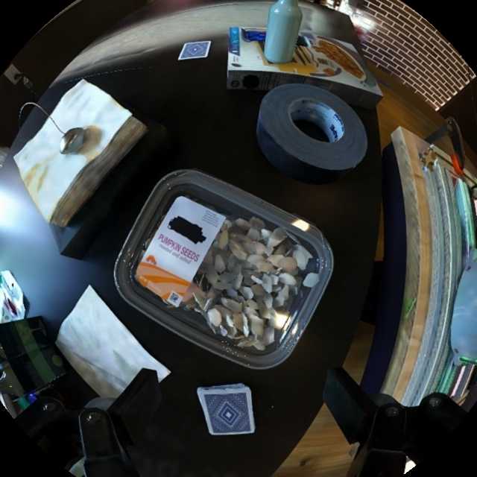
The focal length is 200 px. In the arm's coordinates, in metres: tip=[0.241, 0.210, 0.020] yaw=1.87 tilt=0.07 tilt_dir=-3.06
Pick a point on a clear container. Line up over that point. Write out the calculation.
Clear container: at (215, 272)
Spot straight below the gripper: (239, 336)
Gap right in the image ≈ -0.020 m
Gap up in the image ≈ 0.057 m
Image right, in the arm's axes = (cos(yaw), sin(yaw)) = (cos(1.87), sin(1.87)) = (-0.295, 0.956)
Image up, in the arm's axes = (-sin(yaw), cos(yaw)) = (-0.956, -0.295)
Move = gap right × image right + gap up × image up = -0.020 × (-0.295, 0.956) + 0.057 × (-0.956, -0.295) = (-0.049, -0.036) m
Target = tip + move = (0.241, 0.210) + (-0.049, -0.036) = (0.192, 0.174) m
Distance to move = √((-0.049)² + (-0.036)²) = 0.061 m
Already lined up (within 0.02 m)? 0.061 ≥ 0.02, so no
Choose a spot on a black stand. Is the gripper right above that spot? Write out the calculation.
Black stand: at (75, 247)
Spot straight below the gripper: (239, 336)
Gap right in the image ≈ -0.220 m
Gap up in the image ≈ 0.078 m
Image right, in the arm's axes = (cos(yaw), sin(yaw)) = (cos(1.87), sin(1.87)) = (-0.295, 0.956)
Image up, in the arm's axes = (-sin(yaw), cos(yaw)) = (-0.956, -0.295)
Move = gap right × image right + gap up × image up = -0.220 × (-0.295, 0.956) + 0.078 × (-0.956, -0.295) = (-0.010, -0.233) m
Target = tip + move = (0.241, 0.210) + (-0.010, -0.233) = (0.231, -0.023) m
Distance to move = √((-0.010)² + (-0.233)²) = 0.233 m
Lined up (within 0.02 m)? 0.233 ≥ 0.02, so no
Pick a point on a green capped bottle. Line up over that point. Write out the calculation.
Green capped bottle: at (282, 37)
Spot straight below the gripper: (239, 336)
Gap right in the image ≈ 0.061 m
Gap up in the image ≈ 0.373 m
Image right, in the arm's axes = (cos(yaw), sin(yaw)) = (cos(1.87), sin(1.87)) = (-0.295, 0.956)
Image up, in the arm's axes = (-sin(yaw), cos(yaw)) = (-0.956, -0.295)
Move = gap right × image right + gap up × image up = 0.061 × (-0.295, 0.956) + 0.373 × (-0.956, -0.295) = (-0.375, -0.052) m
Target = tip + move = (0.241, 0.210) + (-0.375, -0.052) = (-0.134, 0.158) m
Distance to move = √((-0.375)² + (-0.052)²) = 0.379 m
Already lined up (within 0.02 m)? 0.379 ≥ 0.02, so no
